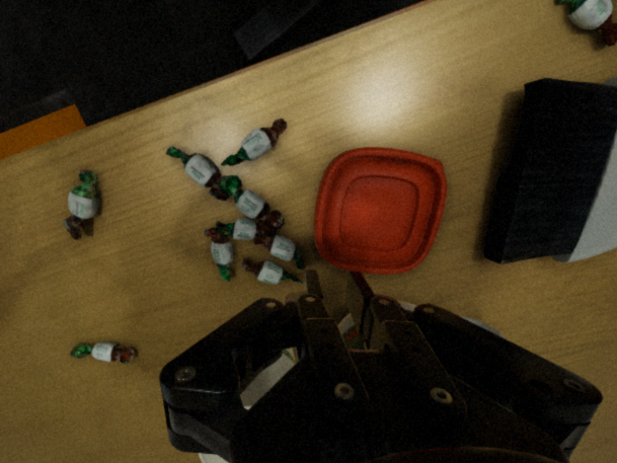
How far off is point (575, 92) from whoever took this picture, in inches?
Its depth is about 8.7 inches.

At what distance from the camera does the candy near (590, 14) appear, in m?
I'd say 0.225 metres.

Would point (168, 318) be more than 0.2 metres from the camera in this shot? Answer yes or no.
yes

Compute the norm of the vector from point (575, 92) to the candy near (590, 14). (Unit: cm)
Roughly 5.4 centimetres.

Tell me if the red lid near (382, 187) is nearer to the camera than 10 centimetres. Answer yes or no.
no

